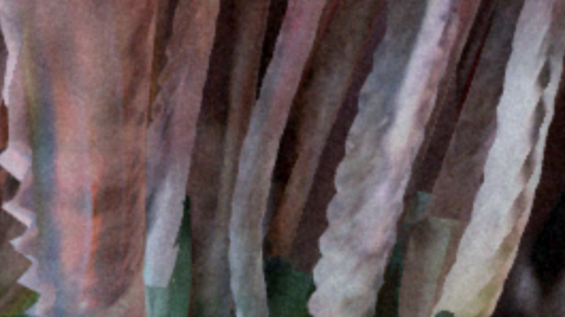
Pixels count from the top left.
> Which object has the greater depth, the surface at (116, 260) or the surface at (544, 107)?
The surface at (544, 107).
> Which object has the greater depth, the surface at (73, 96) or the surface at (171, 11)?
The surface at (171, 11).
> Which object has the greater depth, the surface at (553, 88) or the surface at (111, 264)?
The surface at (553, 88).
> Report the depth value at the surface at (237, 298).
Approximately 0.343m.
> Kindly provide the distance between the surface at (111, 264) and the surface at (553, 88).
Approximately 0.226m.
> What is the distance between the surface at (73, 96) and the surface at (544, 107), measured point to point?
Approximately 0.248m.
